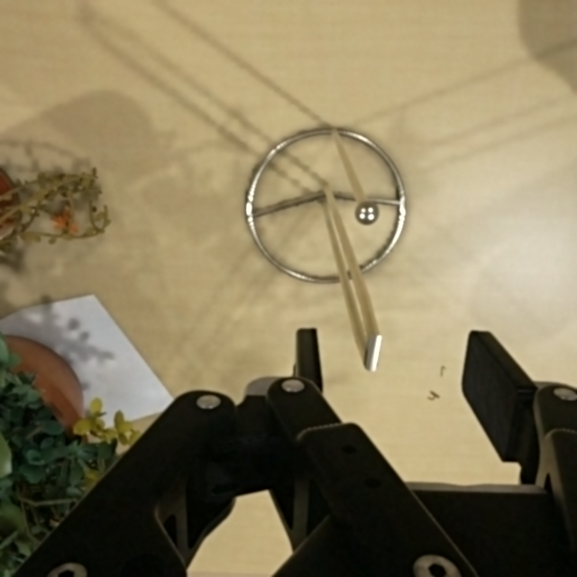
For the spot at [75, 493] and the paper towel holder at [370, 358], how much farther from the camera is the first?
Answer:
around 170 mm
i need the depth for the spot at [245, 332]
Answer:
around 507 mm
How much further from the camera does the spot at [214, 545] appear to be than the spot at [520, 53]?
Answer:
around 204 mm
Based on this photo, what's the distance between the spot at [214, 545] and the paper towel holder at [370, 358]?
Answer:
around 508 mm
Now find how far the spot at [245, 332] is from the spot at [4, 115].
Answer:
around 269 mm
